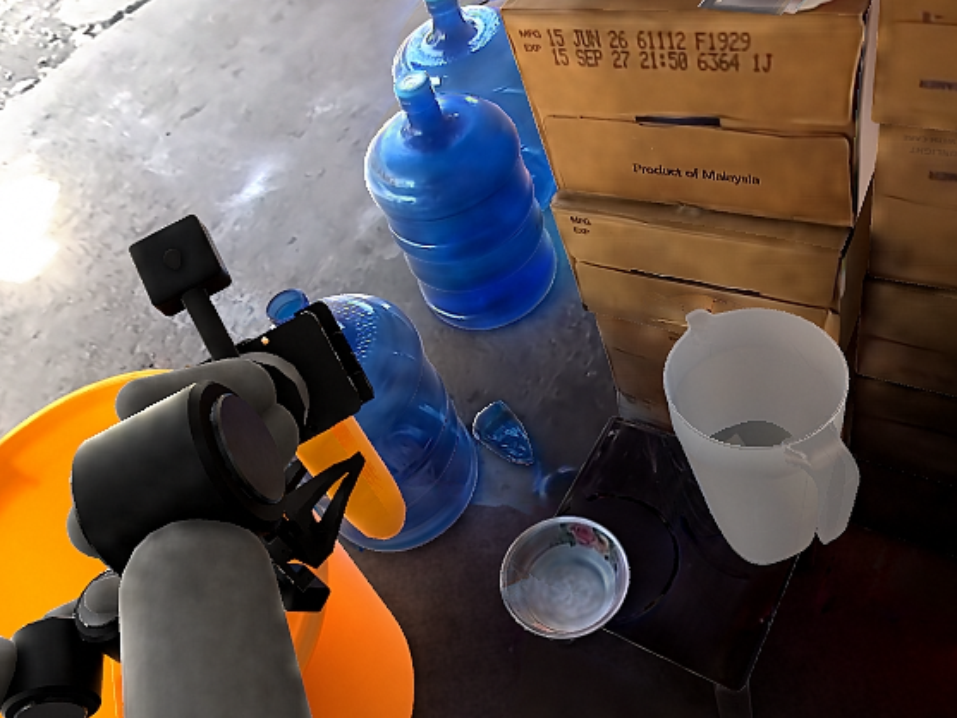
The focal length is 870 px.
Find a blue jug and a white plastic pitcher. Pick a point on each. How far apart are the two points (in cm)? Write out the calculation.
Blue jug: at (457, 231), depth ≈ 141.4 cm
White plastic pitcher: at (746, 413), depth ≈ 101.5 cm
Gap in the image plane ≈ 42.2 cm
Depth gap = 141.4 - 101.5 = 39.9 cm
Total distance = √(gap in the image plane² + depth gap²) = √(42.2² + 39.9²) = 58.1 cm
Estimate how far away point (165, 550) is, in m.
0.295
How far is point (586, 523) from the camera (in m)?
1.039
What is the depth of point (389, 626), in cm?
116.9
